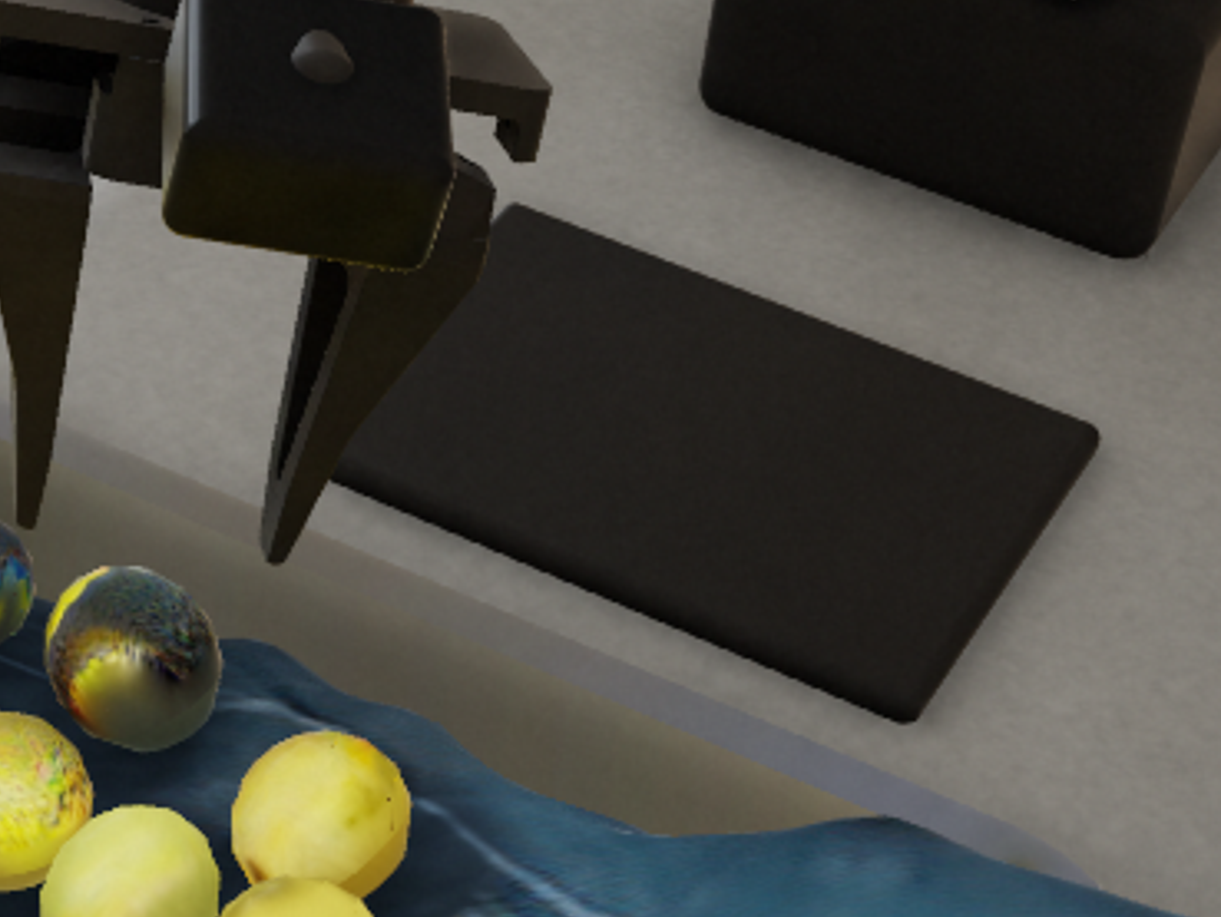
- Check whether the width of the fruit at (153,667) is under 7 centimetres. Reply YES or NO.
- YES
